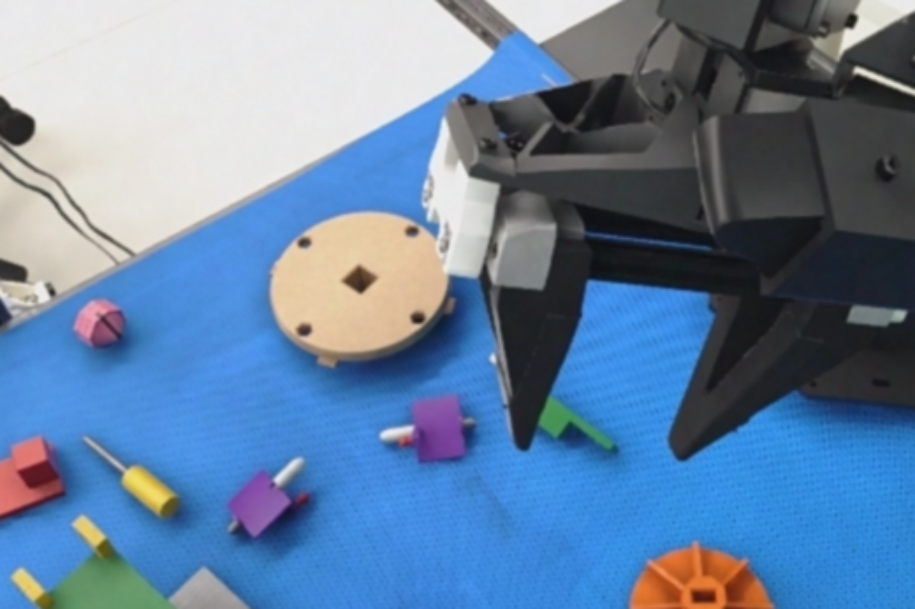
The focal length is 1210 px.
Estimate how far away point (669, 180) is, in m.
0.321
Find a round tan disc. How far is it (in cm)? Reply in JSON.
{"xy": [326, 308], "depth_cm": 75.8}
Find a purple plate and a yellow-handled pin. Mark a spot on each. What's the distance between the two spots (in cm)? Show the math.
Purple plate: at (439, 439), depth: about 71.9 cm
Yellow-handled pin: at (168, 507), depth: about 69.1 cm
Offset in the image plane: about 15.7 cm
Depth offset = 71.9 - 69.1 = 2.8 cm
Distance = sqrt(offset in the image plane^2 + depth offset^2) = sqrt(15.7^2 + 2.8^2) = 15.9 cm
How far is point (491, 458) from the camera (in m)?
0.718
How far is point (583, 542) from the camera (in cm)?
68.2
